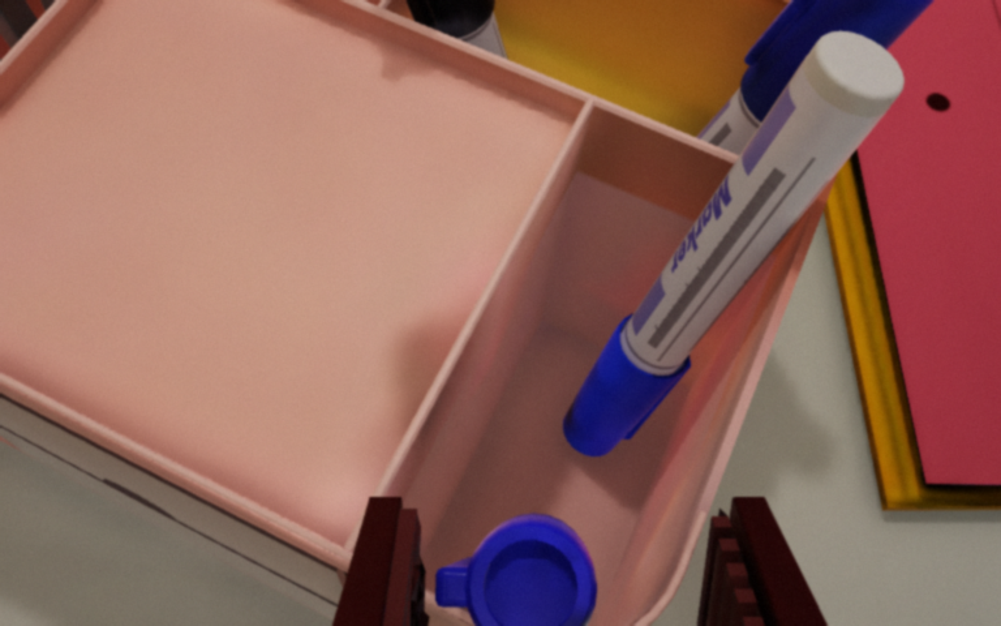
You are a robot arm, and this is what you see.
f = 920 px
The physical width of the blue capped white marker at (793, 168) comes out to 1.4 centimeters.
